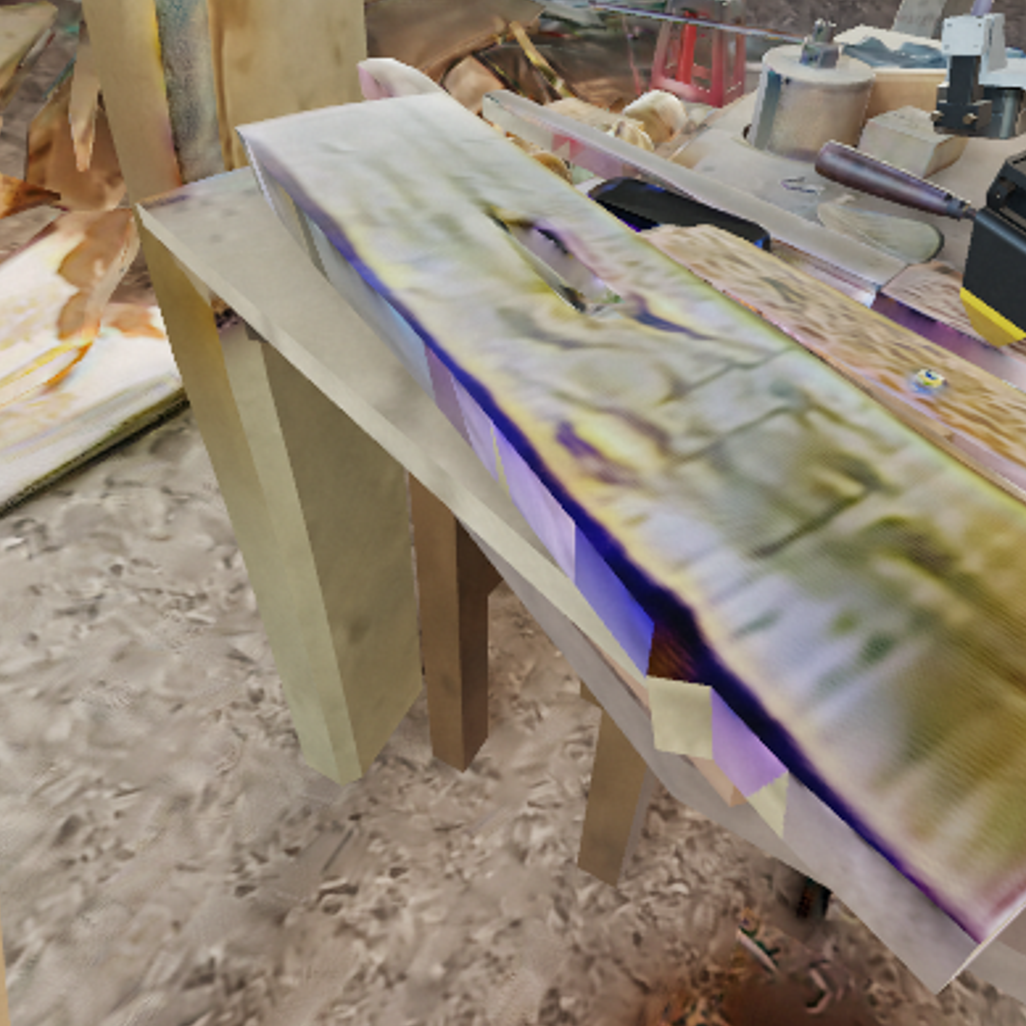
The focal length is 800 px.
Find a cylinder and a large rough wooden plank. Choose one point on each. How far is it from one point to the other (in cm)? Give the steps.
Cylinder: pixel (805, 83), depth ~ 68.0 cm
Large rough wooden plank: pixel (797, 520), depth ~ 21.8 cm
Gap in the image plane ~ 32.8 cm
Depth gap = 68.0 - 21.8 = 46.2 cm
Total distance = sqrt(gap in the image plane**2 + depth gap**2) = sqrt(32.8**2 + 46.2**2) = 56.7 cm
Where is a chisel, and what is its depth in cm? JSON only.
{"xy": [876, 178], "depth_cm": 64.9}
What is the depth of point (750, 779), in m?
0.19
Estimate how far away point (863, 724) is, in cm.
17.4
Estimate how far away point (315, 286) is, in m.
0.38
